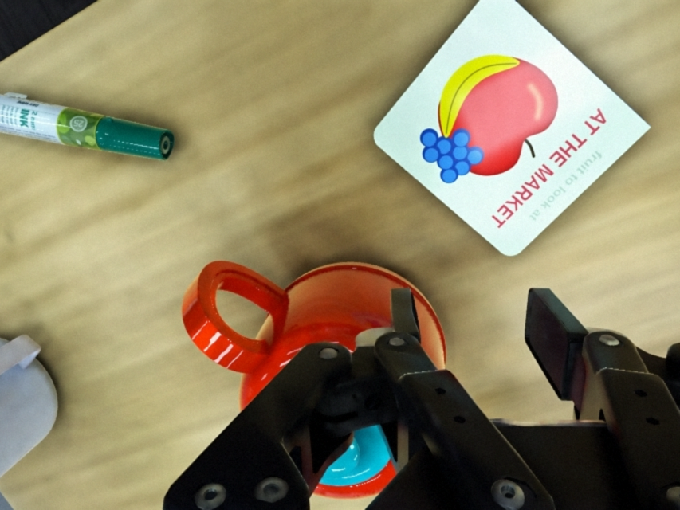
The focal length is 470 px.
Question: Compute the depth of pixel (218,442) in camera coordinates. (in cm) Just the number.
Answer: 8.9

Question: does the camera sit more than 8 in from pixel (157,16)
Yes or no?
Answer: Yes

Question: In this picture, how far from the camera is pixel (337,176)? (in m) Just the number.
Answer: 0.258

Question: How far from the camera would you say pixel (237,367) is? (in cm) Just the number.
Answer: 20.5

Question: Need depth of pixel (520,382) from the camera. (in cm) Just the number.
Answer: 28.0

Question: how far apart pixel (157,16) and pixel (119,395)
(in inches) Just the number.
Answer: 9.6

